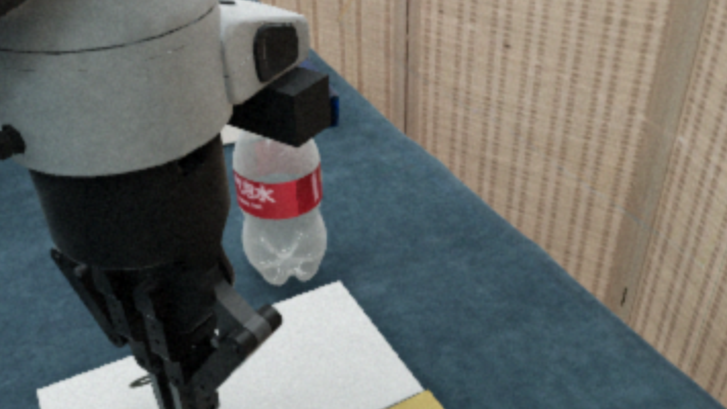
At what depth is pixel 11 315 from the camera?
52.0cm

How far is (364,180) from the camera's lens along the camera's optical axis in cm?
65.6

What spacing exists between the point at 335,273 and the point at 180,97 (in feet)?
1.016

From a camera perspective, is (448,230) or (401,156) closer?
(448,230)

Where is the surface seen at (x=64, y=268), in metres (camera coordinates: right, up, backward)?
(-0.145, -0.031, -0.364)

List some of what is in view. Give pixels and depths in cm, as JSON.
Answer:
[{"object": "clear bottle", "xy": [286, 246], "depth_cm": 50.9}]

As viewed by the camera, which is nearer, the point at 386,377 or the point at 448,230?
the point at 386,377

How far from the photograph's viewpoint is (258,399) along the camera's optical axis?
0.425 metres

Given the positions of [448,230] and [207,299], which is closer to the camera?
[207,299]

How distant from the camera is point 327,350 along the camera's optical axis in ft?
1.495

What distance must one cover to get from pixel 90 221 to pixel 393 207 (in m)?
0.366

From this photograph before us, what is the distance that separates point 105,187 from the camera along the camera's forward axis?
0.269 meters

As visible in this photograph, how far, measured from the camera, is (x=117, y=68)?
0.240 metres

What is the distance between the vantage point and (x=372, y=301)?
1.722 ft

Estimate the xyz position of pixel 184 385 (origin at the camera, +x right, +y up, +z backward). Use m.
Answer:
(-0.084, -0.086, -0.353)

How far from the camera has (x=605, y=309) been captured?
51.3 cm

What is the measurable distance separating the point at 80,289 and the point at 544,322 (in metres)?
0.299

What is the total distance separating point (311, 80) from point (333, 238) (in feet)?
0.910
